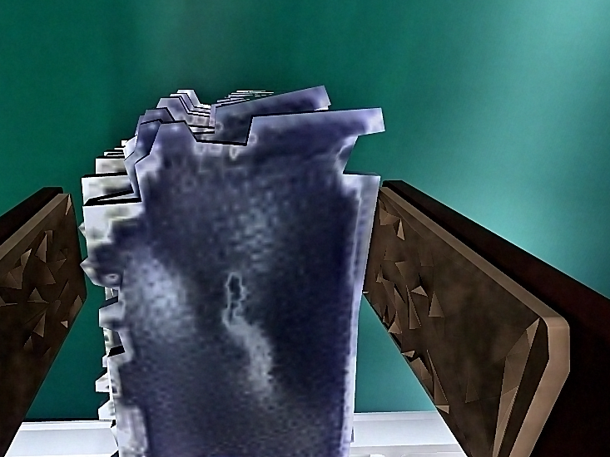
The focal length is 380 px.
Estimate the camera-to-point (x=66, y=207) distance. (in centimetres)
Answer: around 5.9 cm
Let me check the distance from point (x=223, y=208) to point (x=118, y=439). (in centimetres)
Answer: around 6.1 cm
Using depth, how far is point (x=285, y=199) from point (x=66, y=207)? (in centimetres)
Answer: around 3.8 cm
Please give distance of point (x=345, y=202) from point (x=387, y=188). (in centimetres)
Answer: around 0.8 cm
